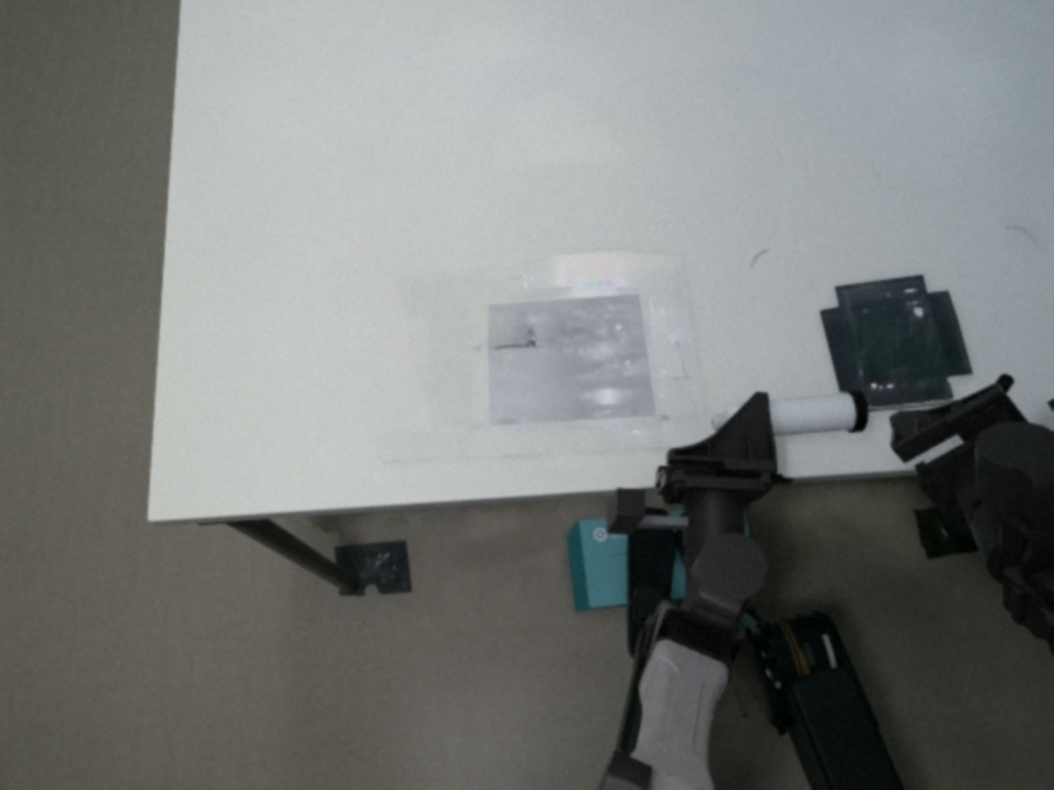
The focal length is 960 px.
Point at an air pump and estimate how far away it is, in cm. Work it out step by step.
Pixel: (806, 412)
Edge pixels: (861, 391), (863, 431)
Size in the image = sqrt((863 - 861)^2 + (431 - 391)^2) = 40 px
Actual size ≈ 3.9 cm
Depth = focal length * actual size / size in the image = 960 * 3.9 / 40 = 93.6 cm
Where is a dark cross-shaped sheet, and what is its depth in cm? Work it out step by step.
Pixel: (916, 353)
Edge pixels: (830, 350), (961, 333)
Size in the image = sqrt((961 - 830)^2 + (350 - 333)^2) = 132 px
Actual size ≈ 15.0 cm
Depth = focal length * actual size / size in the image = 960 * 15.0 / 132 = 109.1 cm
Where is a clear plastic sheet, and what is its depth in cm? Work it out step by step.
Pixel: (488, 348)
Edge pixels: (418, 362), (693, 345)
Size in the image = sqrt((693 - 418)^2 + (362 - 345)^2) = 276 px
Actual size ≈ 31.2 cm
Depth = focal length * actual size / size in the image = 960 * 31.2 / 276 = 108.5 cm
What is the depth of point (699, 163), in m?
1.159
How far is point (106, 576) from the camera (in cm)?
177.1
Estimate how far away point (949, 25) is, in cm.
121.1
